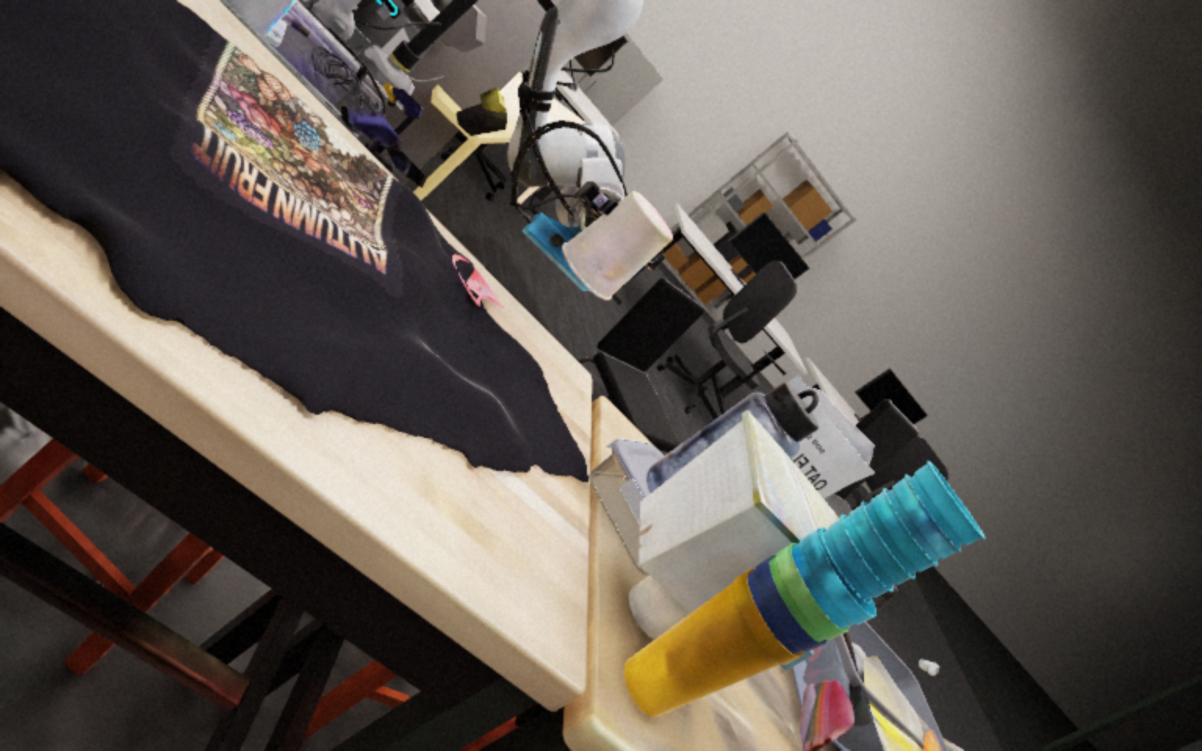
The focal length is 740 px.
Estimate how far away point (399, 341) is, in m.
0.730
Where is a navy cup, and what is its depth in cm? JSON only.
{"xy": [762, 574], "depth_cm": 66.9}
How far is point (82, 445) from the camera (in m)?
0.542
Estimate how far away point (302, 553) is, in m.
0.591
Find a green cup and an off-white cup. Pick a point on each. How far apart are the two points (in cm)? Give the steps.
Green cup: pixel (795, 585), depth ≈ 64.2 cm
Off-white cup: pixel (600, 251), depth ≈ 96.0 cm
Offset across the image ≈ 38.2 cm
Depth offset = 96.0 - 64.2 = 31.8 cm
Straight-line distance = √(offset across the image² + depth offset²) = √(38.2² + 31.8²) = 49.7 cm
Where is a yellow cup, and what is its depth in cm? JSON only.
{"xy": [719, 659], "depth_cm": 67.0}
